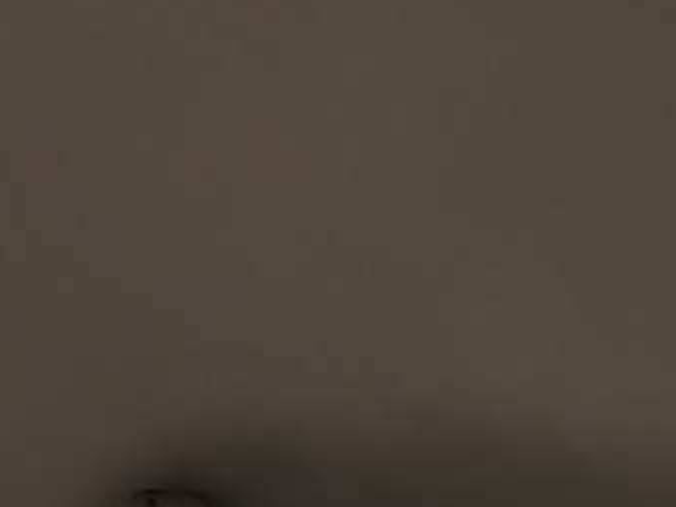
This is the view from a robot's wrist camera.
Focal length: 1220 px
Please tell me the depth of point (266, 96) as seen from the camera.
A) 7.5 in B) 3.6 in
A

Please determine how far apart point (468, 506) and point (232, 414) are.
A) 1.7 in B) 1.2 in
A

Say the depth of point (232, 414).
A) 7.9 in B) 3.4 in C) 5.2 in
A

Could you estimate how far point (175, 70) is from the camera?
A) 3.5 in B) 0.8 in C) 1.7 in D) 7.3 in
D

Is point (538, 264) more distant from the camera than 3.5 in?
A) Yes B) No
A

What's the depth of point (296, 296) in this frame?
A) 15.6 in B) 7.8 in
B

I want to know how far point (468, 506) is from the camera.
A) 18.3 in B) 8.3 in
B

